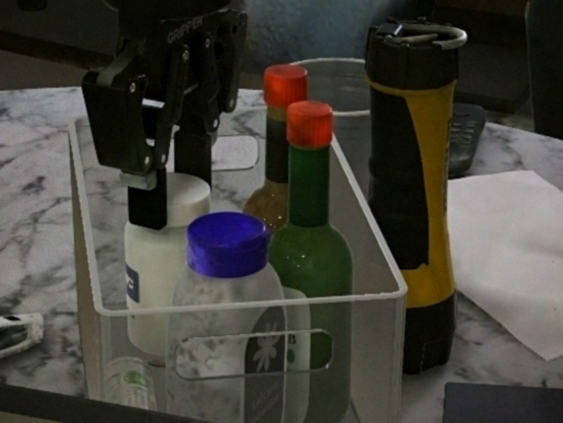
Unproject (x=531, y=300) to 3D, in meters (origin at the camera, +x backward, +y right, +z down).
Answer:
(-1.148, 0.157, 0.056)

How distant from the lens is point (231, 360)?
2.975 feet

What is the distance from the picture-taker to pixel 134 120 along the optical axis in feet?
3.163

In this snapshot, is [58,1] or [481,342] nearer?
[481,342]

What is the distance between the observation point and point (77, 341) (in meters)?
1.103

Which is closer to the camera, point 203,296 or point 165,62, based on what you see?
point 203,296

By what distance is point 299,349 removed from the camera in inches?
38.52

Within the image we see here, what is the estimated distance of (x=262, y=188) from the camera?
1.023 metres

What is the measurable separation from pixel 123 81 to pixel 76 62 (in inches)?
62.21

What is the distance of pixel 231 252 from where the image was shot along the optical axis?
2.943ft

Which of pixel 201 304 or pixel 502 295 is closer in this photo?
pixel 201 304

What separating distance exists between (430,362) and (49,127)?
0.453 metres

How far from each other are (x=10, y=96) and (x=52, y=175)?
161 millimetres

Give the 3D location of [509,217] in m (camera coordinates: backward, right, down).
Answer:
(-1.256, 0.156, 0.004)

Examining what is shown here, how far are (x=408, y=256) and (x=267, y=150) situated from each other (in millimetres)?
106

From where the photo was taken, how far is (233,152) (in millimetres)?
1364

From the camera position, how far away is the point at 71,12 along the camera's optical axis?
2.639 metres

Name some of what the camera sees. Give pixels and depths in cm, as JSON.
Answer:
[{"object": "white patterned sunglasses", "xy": [14, 332], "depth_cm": 109.6}]
